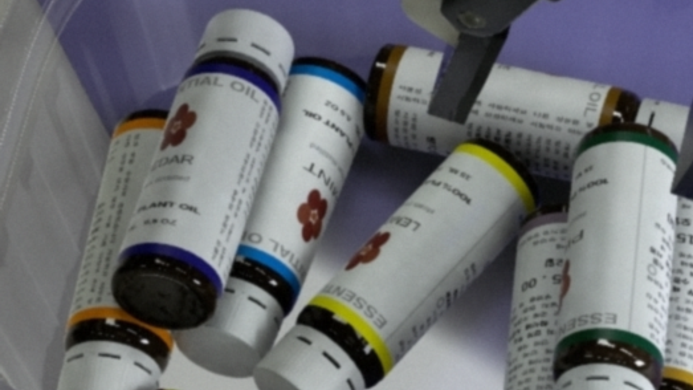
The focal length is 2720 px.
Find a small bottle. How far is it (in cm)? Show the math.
Position in the image: (211, 165)
Endpoints: (153, 326), (242, 58)
Span in the image = √((242 - 153)² + (326 - 58)²) = 282 px
Physical span ≈ 6.6 cm
Depth = focal length × physical span / span in the image = 2720 × 6.6 / 282 = 63.7 cm
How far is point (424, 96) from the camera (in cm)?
63.7
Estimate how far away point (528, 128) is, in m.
0.63
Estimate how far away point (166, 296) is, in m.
0.59
